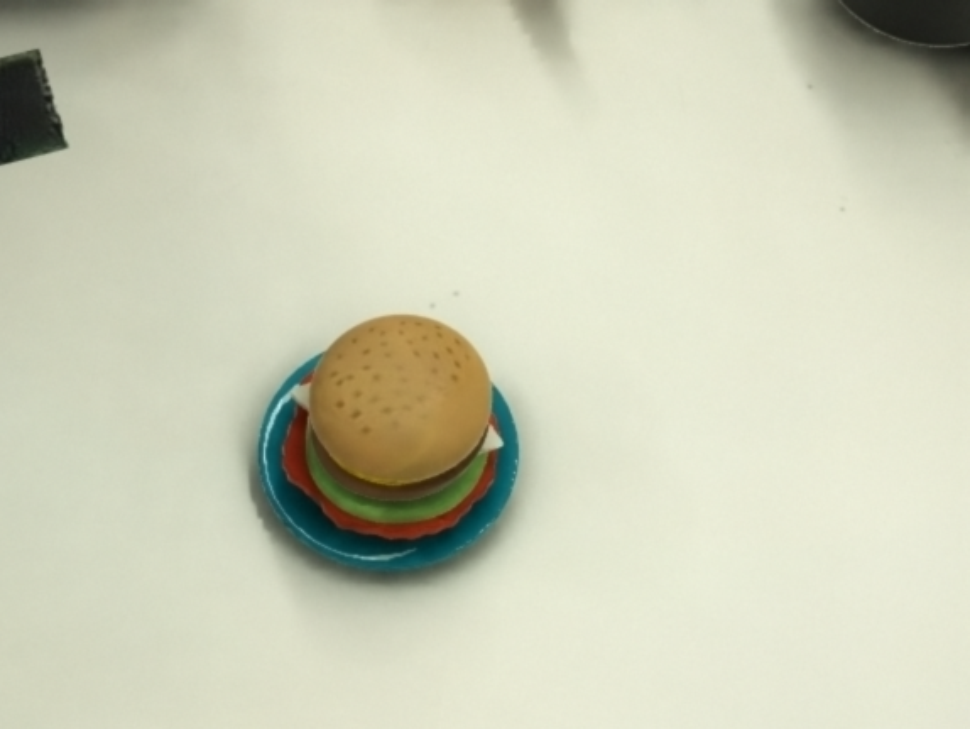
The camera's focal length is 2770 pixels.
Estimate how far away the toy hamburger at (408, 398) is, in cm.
99.4
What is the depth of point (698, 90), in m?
1.12
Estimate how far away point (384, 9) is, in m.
1.14
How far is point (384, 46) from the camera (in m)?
1.13
